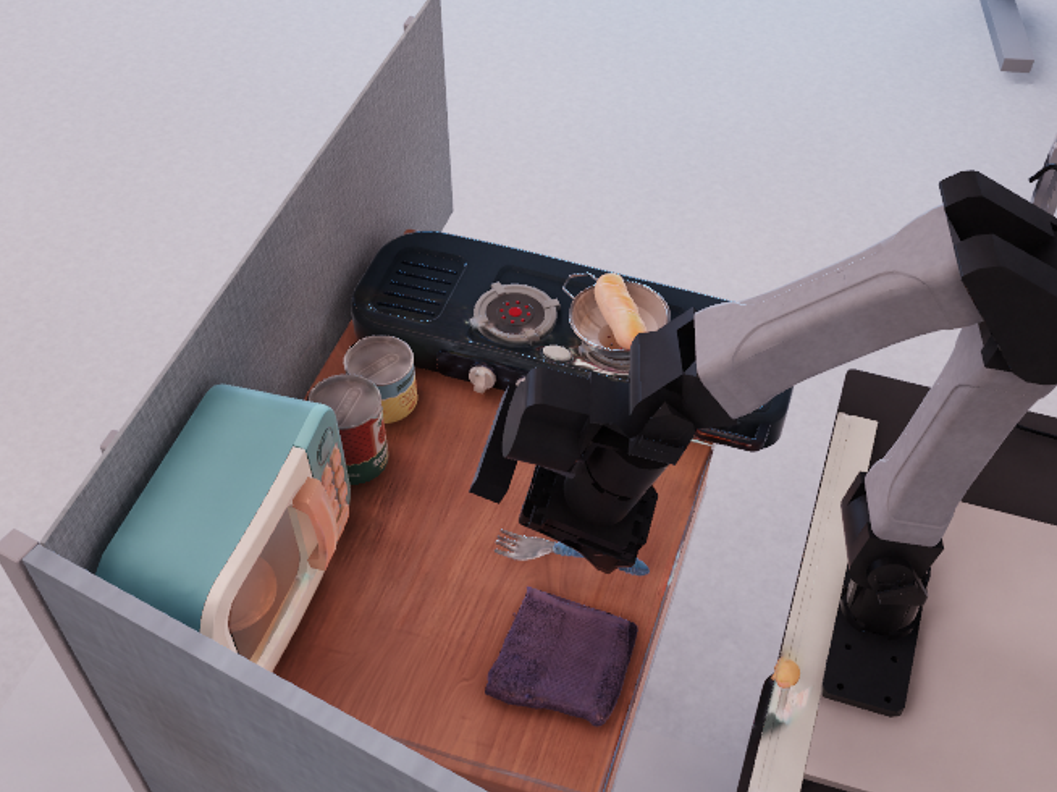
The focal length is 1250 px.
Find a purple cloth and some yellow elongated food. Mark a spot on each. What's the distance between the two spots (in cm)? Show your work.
Purple cloth: pixel (560, 661), depth ≈ 104.6 cm
Yellow elongated food: pixel (613, 311), depth ≈ 119.0 cm
Gap in the image plane ≈ 31.7 cm
Depth gap = 119.0 − 104.6 = 14.4 cm
Total distance = √(gap in the image plane² + depth gap²) = √(31.7² + 14.4²) = 34.8 cm
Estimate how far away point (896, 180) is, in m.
2.64
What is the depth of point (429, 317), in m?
1.25
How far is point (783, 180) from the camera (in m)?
2.62
